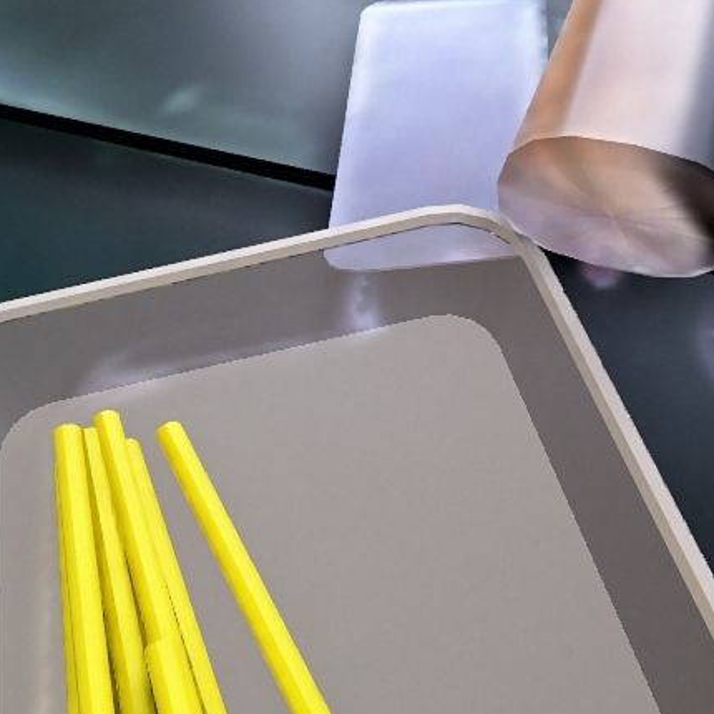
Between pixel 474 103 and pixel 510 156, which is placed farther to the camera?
pixel 474 103

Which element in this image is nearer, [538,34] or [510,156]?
[510,156]

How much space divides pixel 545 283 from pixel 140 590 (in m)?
0.056

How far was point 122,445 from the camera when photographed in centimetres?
10.7

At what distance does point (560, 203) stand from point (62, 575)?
70mm

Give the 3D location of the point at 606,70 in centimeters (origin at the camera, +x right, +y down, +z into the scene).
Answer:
(2.8, -3.2, 10.0)

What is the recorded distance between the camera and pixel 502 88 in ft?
0.463

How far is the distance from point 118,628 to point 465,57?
0.103 metres

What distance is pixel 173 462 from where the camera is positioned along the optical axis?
0.109m

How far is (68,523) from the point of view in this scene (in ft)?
0.322

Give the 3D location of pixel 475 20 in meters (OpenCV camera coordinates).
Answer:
(0.021, -0.058, 0.151)

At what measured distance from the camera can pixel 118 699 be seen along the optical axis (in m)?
0.094

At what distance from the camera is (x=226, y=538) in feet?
0.338

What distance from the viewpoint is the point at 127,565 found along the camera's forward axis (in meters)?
0.100

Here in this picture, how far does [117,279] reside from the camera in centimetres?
10.5

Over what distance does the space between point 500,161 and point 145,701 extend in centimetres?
8.7

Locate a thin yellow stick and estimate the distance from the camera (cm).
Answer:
[291, 679], 9.5 cm
